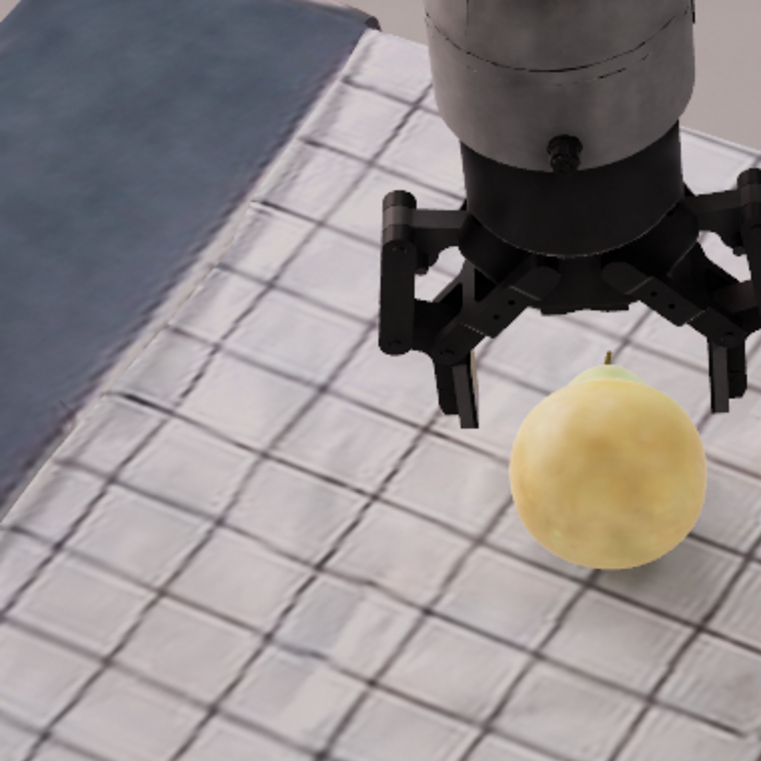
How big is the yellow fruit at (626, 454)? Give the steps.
Real span: about 7.4 cm
Opposite edges: (538, 543), (678, 403)
Span in pixels = sqrt((678 - 538)^2 + (543 - 403)^2) = 198 px
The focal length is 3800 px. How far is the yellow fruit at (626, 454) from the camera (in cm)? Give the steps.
Depth = focal length * real span / span in pixels = 3800 * 7.4 / 198 = 142.0 cm
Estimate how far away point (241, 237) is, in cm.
157.2
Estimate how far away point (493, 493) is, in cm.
147.4
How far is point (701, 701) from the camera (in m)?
1.403
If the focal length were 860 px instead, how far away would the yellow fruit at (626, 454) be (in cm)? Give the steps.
Depth = focal length * real span / span in pixels = 860 * 7.4 / 198 = 32.1 cm
